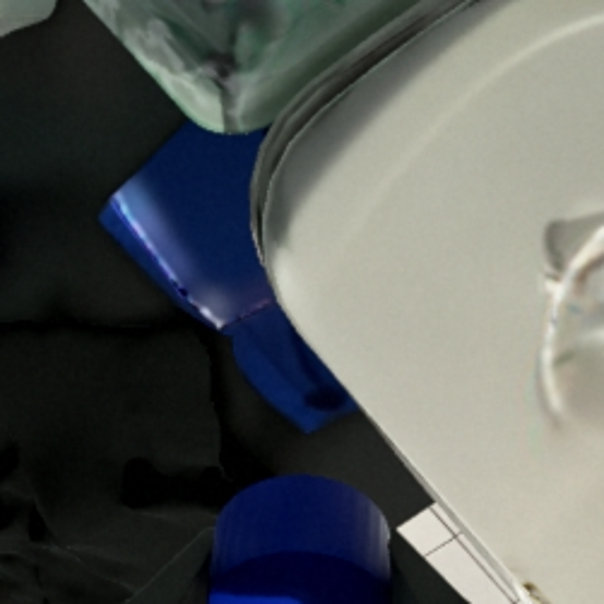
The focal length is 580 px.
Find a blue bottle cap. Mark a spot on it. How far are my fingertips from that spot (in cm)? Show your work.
Where the fingertips would meet: at (301, 553), depth ≈ 10.9 cm
Blue bottle cap: at (321, 545), depth ≈ 8.3 cm
Forward = object depth − fingertip depth = 8.3 − 10.9 = -2.6 cm
Right of the fingertips ≈ 0.3 cm
Down from the fingertips ≈ -1.0 cm
Total distance = √(forward² + right² + down²) = √((-2.6)² + 0.3² + (-1.0)²) = 2.8 cm
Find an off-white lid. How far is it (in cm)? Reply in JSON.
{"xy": [600, 152], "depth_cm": 13.4}
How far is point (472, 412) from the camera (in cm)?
15.7
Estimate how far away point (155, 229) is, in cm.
33.4
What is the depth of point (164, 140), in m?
0.32
